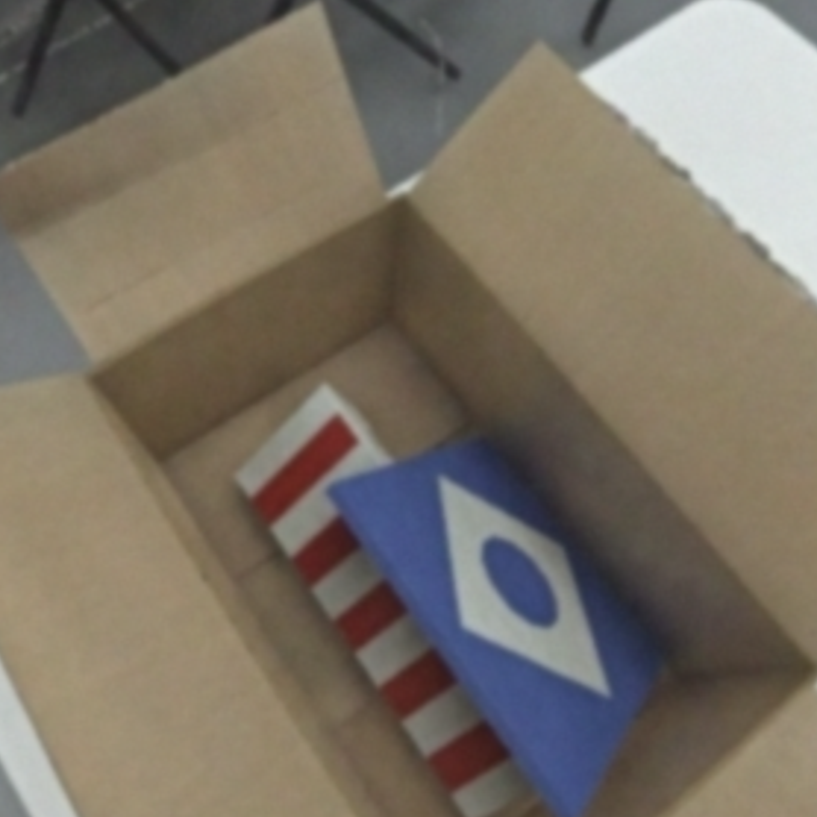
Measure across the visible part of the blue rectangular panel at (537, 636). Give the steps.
Real size ≈ 12.5 cm
Endpoints: (411, 458), (616, 747)
Size in the image = √((616 − 411)² + (747 − 458)²) = 354 px
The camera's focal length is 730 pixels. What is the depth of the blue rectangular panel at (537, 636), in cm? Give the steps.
Distance = focal length × real size / size in the image = 730 × 12.5 / 354 = 25.8 cm
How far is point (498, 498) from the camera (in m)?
0.316
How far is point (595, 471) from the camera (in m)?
0.278
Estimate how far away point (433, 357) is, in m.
0.353
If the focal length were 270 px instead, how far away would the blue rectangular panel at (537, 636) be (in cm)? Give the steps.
Distance = focal length × real size / size in the image = 270 × 12.5 / 354 = 9.5 cm
